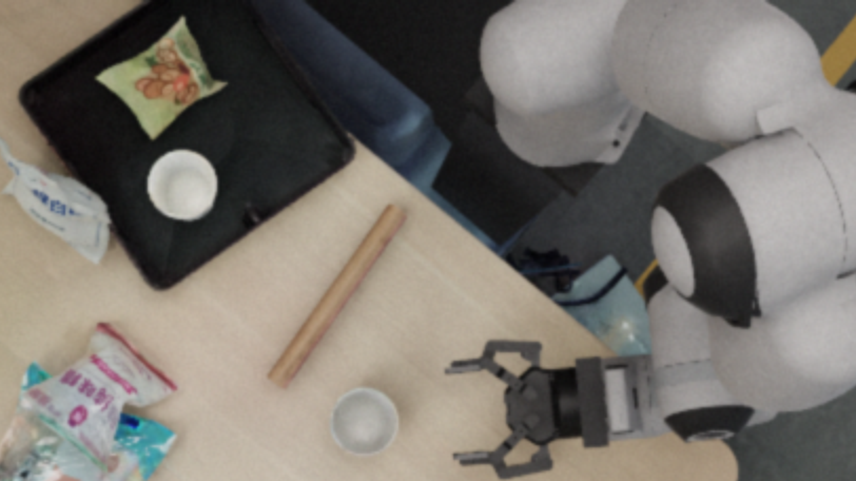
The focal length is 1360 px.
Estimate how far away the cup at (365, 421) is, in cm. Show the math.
Real span ≈ 7.5 cm
Opposite edges: (329, 421), (397, 421)
Apparent span = 397 − 329 = 68 px
Distance = focal length × real span / apparent span = 1360 × 7.5 / 68 = 150.0 cm
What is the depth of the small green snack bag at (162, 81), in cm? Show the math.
Real span ≈ 9.6 cm
Opposite edges: (128, 105), (200, 56)
Apparent span = √((200 − 128)² + (105 − 56)²) = 87 px
Distance = focal length × real span / apparent span = 1360 × 9.6 / 87 = 150.1 cm
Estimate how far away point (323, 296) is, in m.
1.53
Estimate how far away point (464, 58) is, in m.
2.23
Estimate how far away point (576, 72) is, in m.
1.17
